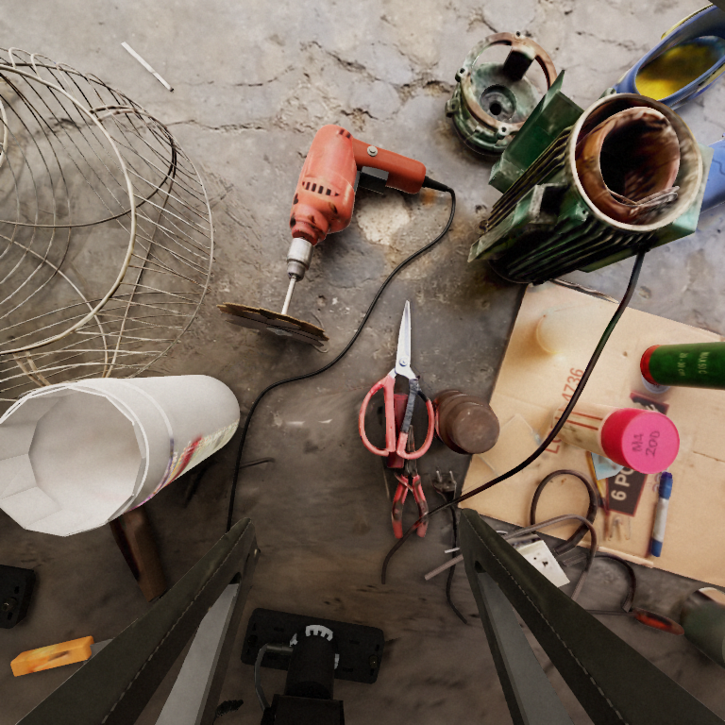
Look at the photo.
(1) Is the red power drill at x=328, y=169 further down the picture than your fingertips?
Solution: no
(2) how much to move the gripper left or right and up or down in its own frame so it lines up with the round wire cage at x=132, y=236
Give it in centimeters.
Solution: 21.9 centimeters left and 12.2 centimeters up
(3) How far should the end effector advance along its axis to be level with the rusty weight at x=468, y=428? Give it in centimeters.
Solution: 19.4 centimeters
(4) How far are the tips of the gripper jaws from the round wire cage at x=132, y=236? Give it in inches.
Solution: 12.9 inches
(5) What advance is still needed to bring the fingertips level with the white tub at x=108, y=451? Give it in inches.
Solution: 6.8 inches
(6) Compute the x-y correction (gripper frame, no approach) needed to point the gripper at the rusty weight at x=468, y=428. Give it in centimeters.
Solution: 14.3 centimeters right and 9.7 centimeters down
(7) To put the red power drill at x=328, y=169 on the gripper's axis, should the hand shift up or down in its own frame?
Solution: up
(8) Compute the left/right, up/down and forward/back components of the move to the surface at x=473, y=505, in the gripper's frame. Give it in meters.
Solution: 0.180 meters right, 0.250 meters down and 0.208 meters forward
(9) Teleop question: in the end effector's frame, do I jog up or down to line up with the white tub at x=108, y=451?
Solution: down
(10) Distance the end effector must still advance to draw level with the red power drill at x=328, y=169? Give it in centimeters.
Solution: 31.2 centimeters
